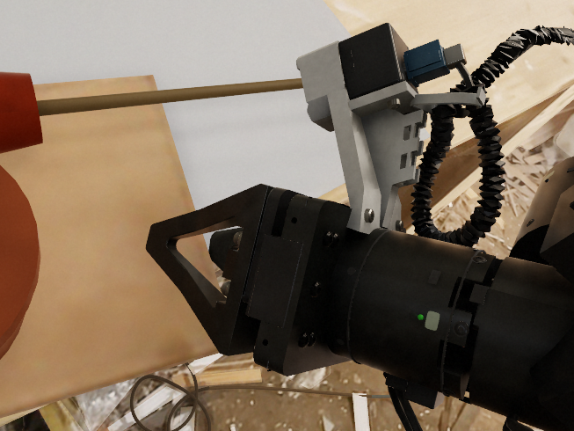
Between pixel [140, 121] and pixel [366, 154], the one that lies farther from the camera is pixel [140, 121].
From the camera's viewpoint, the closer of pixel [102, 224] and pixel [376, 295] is pixel [376, 295].
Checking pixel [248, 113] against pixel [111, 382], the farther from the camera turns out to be pixel [248, 113].
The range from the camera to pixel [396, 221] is 10 in.
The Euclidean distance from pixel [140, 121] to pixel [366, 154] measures 6 in.
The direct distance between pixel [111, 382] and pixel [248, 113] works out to 8 in.
